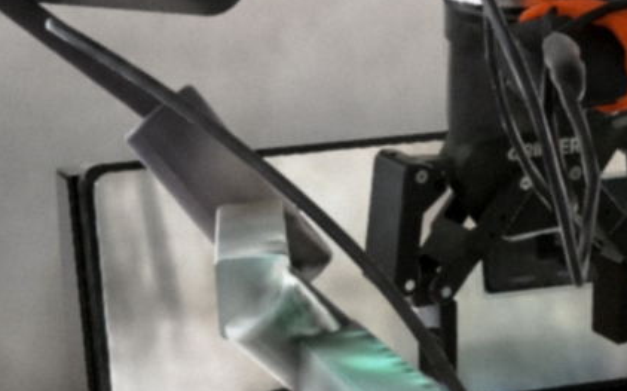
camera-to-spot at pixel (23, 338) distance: 62.6 inches
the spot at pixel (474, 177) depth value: 40.6 inches
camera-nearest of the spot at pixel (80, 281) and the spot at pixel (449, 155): the spot at pixel (449, 155)
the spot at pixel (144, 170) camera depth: 57.5 inches
